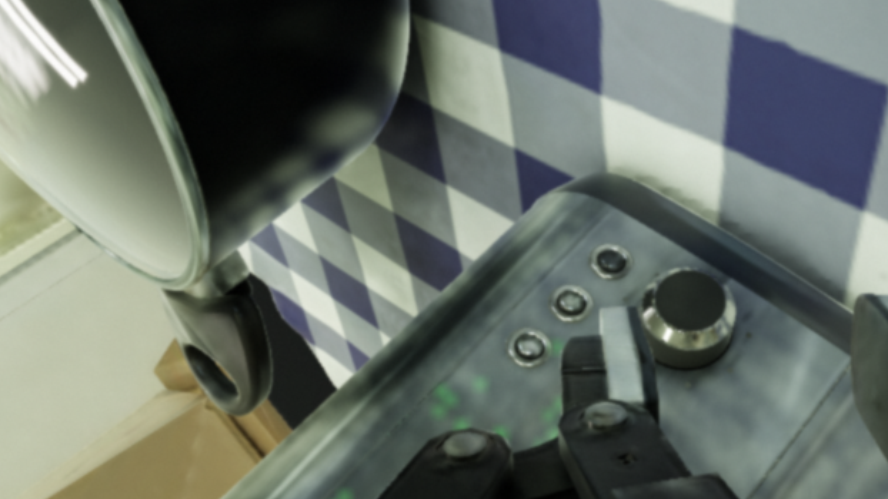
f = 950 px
Operator: In this wrist-cam shot, is the glass pot lid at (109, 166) on the left or the right side of the fingers?
Robot: left
Operator: What's the left-right, up-down, front-back correction to get the jaws on the spot at (334, 121)? Round it.
Robot: 0.11 metres left / 0.01 metres up / 0.15 metres forward
Operator: How deep is the glass pot lid relative to the fingertips, in the gripper's pointing direction? Round it.
Robot: 0.11 metres
Operator: sideways offset the spot at (516, 247) vs gripper
Round it.
Robot: 0.04 metres left
Operator: The gripper tips — how far from the spot at (641, 235)? Round it.
Robot: 0.11 metres
Operator: how far forward along the gripper's axis is the spot at (516, 247) relative to the finger tips
Round it.
Robot: 0.11 metres
